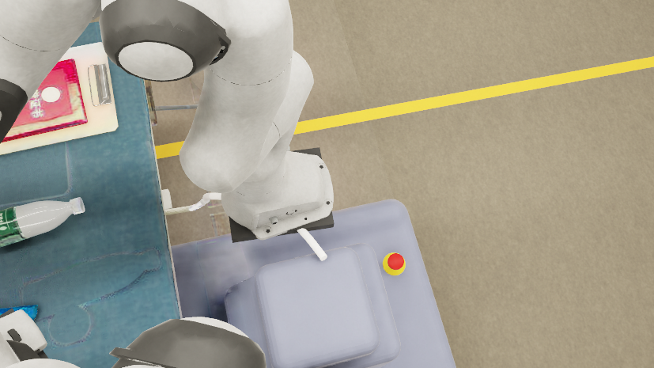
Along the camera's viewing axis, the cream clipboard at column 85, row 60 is 1.32 meters out.
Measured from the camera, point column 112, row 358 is 1.10 meters away.
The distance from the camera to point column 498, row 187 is 2.06 meters.
